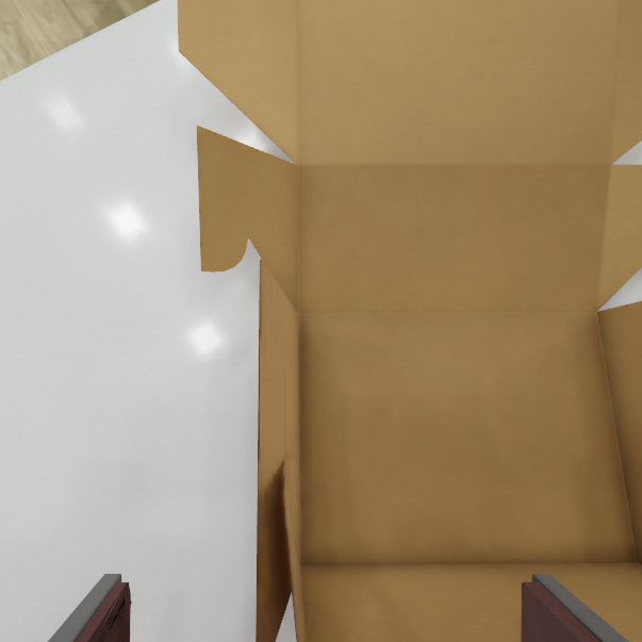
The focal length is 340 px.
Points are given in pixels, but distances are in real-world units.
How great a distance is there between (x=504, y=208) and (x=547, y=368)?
8.7cm

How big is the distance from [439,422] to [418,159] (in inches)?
5.32

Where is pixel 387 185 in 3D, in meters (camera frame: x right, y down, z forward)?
(0.032, -0.069, 0.184)

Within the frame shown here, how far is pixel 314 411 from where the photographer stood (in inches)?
6.69

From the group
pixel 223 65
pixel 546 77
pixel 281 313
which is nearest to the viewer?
pixel 281 313

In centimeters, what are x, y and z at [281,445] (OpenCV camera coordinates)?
(-1.6, 4.8, 12.6)

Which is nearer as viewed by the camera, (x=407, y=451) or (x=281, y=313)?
(x=281, y=313)

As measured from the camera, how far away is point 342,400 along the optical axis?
0.173 meters

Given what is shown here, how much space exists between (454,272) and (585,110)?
4.06 inches

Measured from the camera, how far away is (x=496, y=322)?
0.192 metres

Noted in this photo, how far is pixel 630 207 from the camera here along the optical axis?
0.198 metres

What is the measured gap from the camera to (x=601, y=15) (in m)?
0.196

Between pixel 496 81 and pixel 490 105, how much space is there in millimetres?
12

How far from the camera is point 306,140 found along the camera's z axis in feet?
0.587

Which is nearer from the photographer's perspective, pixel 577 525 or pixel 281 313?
pixel 281 313

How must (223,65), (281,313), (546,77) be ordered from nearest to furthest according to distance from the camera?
(281,313), (223,65), (546,77)

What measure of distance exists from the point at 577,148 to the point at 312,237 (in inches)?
5.64

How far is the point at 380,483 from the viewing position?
0.542 ft

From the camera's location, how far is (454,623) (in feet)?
0.394

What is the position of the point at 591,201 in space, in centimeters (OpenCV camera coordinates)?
(13.9, -6.1, 19.6)

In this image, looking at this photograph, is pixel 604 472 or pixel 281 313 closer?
pixel 281 313

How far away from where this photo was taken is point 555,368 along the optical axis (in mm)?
189

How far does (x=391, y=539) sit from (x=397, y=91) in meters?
0.223
